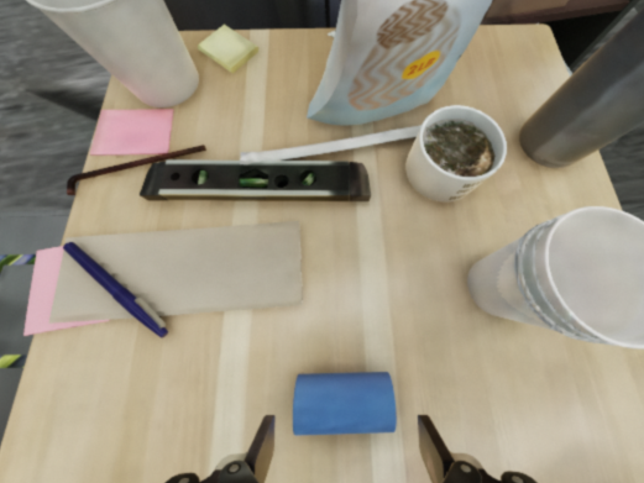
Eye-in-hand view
What distance is the blue cylinder block near column 312, row 413 from the camera at?
Answer: 201 mm.
How far is the flat rectangular strip near column 145, row 263 located from the blue cylinder block near column 312, row 413?
Answer: 208 mm.
How far into the scene is the long white strip near column 312, row 150, counting from the camera?
Answer: 279 mm.
What is the depth separation between the spot at column 534, row 129 and the pink sticky note near column 130, row 131, the farther of the two?
Answer: 56 mm.
Depth of the flat rectangular strip near column 145, row 263 from the viewer?
Answer: 272 mm.
Range to the spot at column 109, row 445?
Answer: 241 mm.
